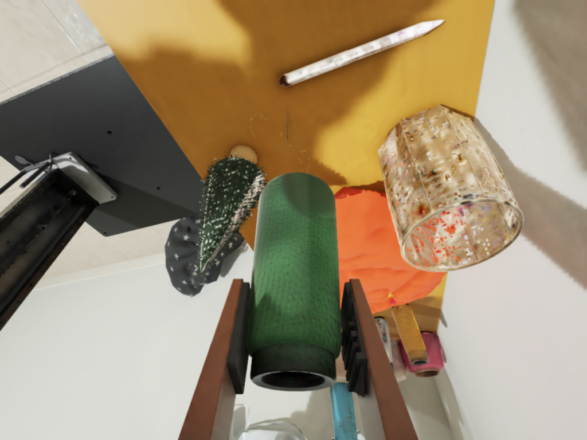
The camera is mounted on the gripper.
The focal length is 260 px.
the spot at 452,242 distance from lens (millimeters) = 249
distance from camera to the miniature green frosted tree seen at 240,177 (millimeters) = 234
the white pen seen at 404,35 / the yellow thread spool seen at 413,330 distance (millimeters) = 475
